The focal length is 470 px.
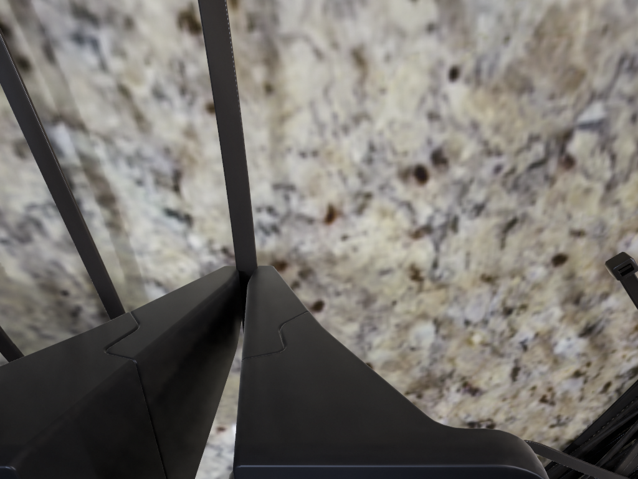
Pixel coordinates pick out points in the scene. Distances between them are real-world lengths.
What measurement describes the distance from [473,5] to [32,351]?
0.161 m

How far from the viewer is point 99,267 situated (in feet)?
0.398

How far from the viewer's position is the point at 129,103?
0.117 metres

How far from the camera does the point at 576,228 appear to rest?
0.150 meters

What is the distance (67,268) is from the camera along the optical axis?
13.6 cm

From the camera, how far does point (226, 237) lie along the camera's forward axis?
13.7cm

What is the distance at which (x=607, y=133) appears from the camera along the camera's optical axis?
0.137 meters

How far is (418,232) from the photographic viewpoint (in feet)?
0.473

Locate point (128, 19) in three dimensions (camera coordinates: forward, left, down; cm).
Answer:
(10.9, 4.4, -5.1)

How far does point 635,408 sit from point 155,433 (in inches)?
7.72

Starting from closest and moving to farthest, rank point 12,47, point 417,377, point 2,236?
point 12,47 → point 2,236 → point 417,377

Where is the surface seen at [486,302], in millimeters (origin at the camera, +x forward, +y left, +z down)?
(160, -57, 22)

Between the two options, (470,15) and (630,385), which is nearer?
(470,15)

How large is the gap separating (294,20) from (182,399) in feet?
0.290

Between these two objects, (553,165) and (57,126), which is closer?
(57,126)

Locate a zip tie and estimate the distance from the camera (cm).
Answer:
(240,186), 9.7 cm

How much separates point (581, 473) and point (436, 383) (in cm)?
8.9

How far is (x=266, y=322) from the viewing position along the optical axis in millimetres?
73
